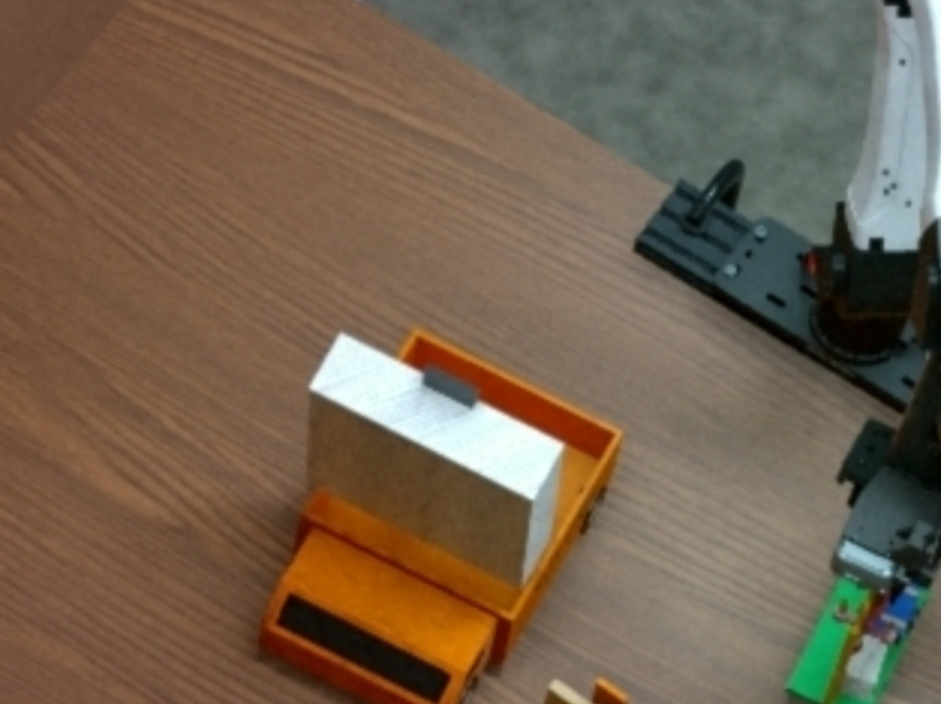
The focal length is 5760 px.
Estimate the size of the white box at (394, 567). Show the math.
Physical size ≈ 24.5 cm
Edge pixels: (336, 685), (495, 367)
Size in pixels = √((495 - 336)² + (685 - 367)²) = 356 px
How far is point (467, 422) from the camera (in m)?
3.56
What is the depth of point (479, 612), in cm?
373.7
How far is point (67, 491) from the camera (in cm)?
381.5
